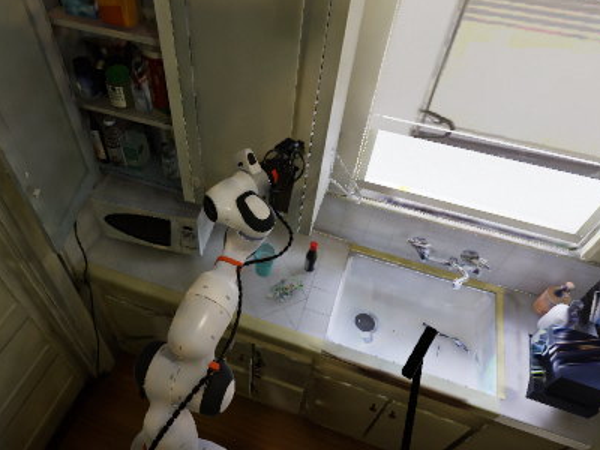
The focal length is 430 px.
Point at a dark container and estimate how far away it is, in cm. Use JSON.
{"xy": [90, 86], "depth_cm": 145.4}
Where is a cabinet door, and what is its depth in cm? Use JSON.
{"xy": [14, 35], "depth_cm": 112.4}
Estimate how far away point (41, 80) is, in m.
1.263
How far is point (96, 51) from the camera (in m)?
1.460
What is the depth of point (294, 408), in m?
2.161
